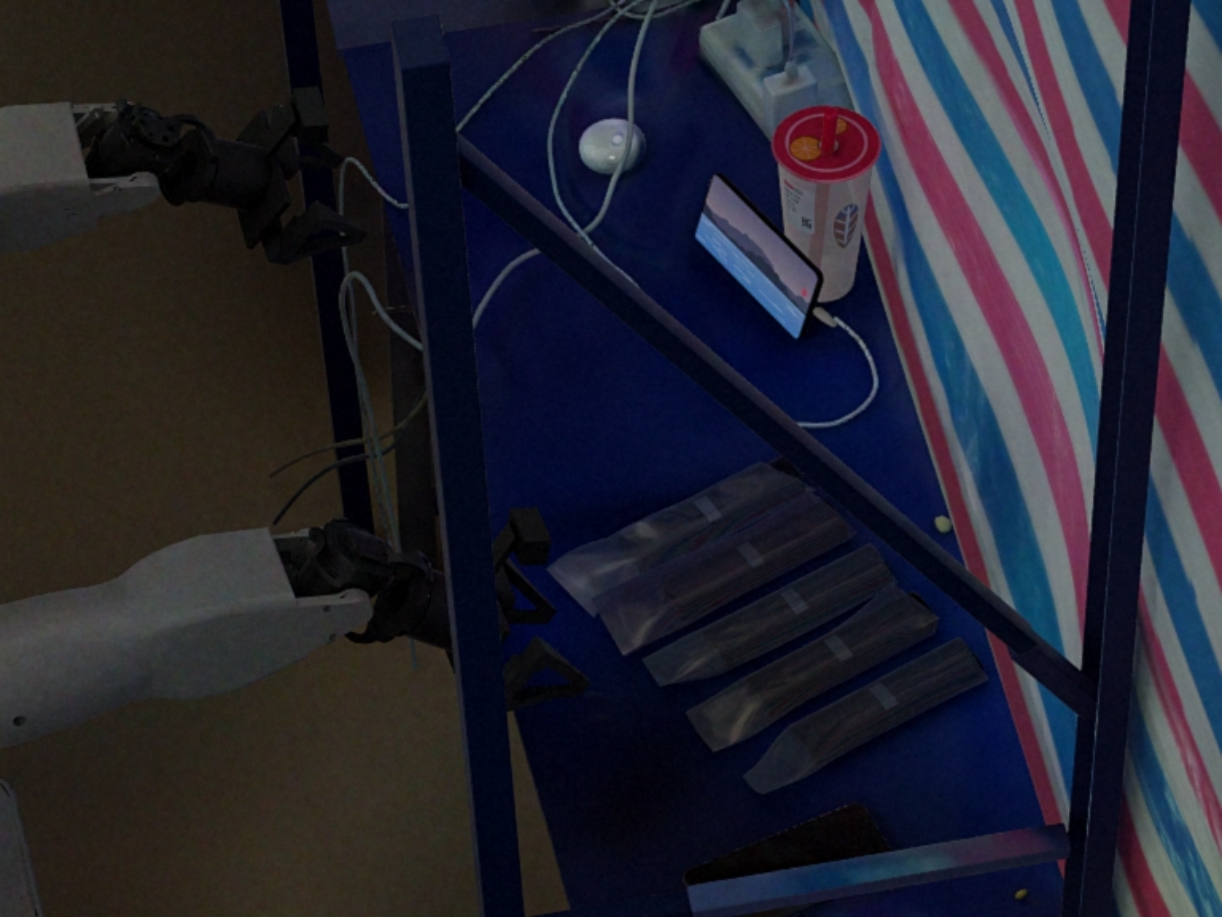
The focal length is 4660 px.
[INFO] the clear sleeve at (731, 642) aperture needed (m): 0.04
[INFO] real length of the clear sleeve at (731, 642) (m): 0.22
